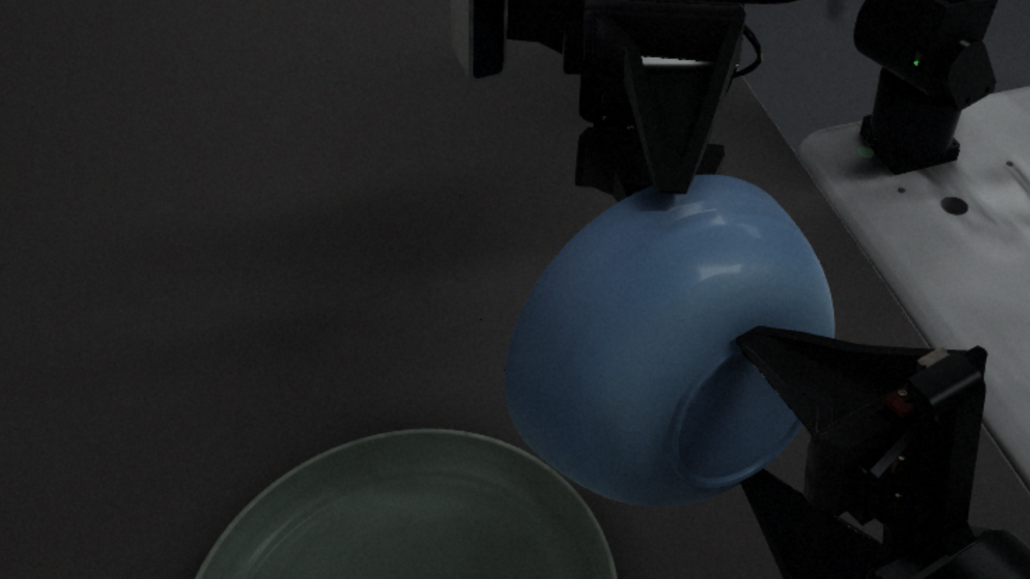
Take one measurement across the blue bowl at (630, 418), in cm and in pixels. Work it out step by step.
True size ≈ 12.4 cm
Edges: (554, 468), (797, 225)
Size in pixels = √((797 - 554)² + (468 - 225)²) = 344 px
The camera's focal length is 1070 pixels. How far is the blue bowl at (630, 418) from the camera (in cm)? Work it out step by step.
Distance from the camera = focal length × true size / size in pixels = 1070 × 12.4 / 344 = 38.6 cm
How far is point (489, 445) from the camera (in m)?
0.56
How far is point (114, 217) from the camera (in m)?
0.71
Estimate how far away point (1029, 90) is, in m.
0.87
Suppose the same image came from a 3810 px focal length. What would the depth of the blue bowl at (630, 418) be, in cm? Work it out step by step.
Distance from the camera = focal length × true size / size in pixels = 3810 × 12.4 / 344 = 137.3 cm
